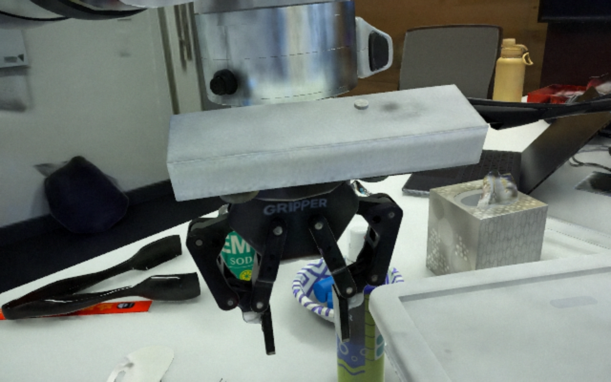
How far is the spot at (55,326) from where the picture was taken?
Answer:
The depth is 64 cm.
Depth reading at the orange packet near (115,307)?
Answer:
Roughly 66 cm.
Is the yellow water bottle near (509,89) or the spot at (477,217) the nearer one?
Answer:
Looks like the spot at (477,217).
